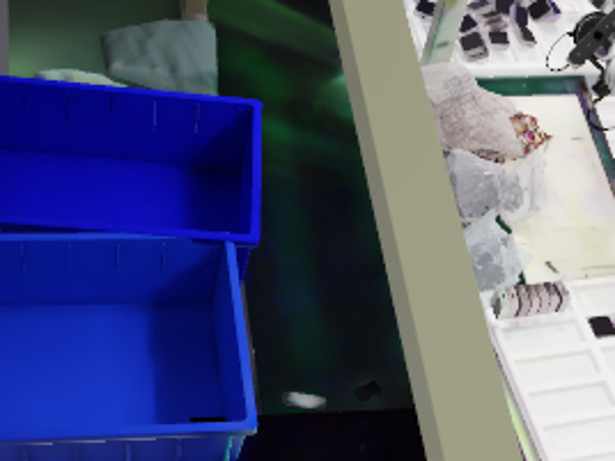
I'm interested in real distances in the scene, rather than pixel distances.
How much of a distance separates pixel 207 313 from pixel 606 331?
704mm

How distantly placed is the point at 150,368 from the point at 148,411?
84 mm

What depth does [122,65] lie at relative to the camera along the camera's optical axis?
2.543m

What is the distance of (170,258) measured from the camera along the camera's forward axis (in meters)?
2.124

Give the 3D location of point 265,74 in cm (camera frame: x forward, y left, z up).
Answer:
(260.5, 8.3, 30.5)

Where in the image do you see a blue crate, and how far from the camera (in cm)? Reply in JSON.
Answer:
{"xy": [12, 154], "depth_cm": 237.0}

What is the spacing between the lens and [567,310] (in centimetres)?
231.5

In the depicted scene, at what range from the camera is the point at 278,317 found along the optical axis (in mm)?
2227

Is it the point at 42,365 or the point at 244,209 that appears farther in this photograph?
the point at 244,209

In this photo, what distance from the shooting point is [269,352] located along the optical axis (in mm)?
2178

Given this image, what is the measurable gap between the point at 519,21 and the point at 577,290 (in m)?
0.688

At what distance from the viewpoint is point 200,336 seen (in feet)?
7.130

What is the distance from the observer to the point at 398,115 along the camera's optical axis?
115.1 centimetres

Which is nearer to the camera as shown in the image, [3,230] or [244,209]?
[3,230]

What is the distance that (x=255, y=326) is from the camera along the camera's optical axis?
7.242ft

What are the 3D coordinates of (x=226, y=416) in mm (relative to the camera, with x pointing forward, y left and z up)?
(2073, 131, -297)

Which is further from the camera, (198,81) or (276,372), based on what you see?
(198,81)

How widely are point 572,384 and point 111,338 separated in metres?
0.780
